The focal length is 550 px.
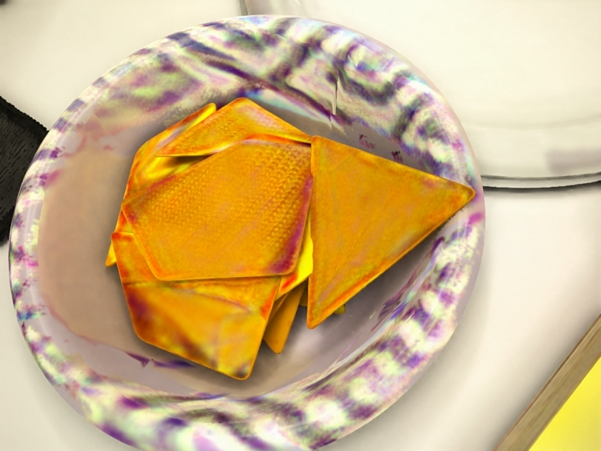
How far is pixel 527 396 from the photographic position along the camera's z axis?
17.6cm

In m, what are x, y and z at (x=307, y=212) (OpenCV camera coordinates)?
(0.002, -0.004, 0.184)

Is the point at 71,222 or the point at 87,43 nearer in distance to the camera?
the point at 71,222

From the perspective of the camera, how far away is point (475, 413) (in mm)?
176

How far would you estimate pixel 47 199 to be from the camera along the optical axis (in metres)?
0.184

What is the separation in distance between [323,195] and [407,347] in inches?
2.37

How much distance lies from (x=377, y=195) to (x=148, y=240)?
0.079 meters

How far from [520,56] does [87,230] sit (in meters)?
0.179

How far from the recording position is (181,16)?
9.96 inches

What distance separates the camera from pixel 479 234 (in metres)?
0.158

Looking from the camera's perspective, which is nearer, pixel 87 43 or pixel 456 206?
pixel 456 206

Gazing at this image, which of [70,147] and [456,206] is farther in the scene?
[70,147]

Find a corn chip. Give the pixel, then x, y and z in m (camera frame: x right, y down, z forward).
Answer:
[363,204], at (0.020, -0.007, 0.175)

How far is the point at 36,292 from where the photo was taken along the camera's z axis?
171 mm

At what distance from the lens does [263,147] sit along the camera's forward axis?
19.6cm

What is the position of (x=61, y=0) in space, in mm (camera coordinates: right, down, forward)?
(-116, -109, 267)

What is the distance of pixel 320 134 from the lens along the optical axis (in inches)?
8.52

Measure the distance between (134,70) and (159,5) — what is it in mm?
77
